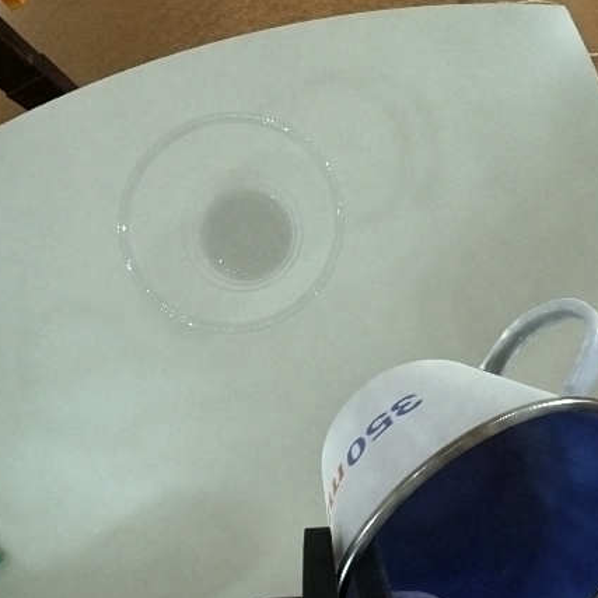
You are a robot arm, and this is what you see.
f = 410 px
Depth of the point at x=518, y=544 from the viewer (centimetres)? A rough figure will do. 13 cm
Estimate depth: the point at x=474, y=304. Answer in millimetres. 251 mm
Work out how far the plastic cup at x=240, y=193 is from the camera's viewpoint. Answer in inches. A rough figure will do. 9 in
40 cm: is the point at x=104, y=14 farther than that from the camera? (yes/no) Yes
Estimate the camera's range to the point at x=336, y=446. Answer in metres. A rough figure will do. 0.14 m
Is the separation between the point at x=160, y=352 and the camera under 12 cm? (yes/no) No
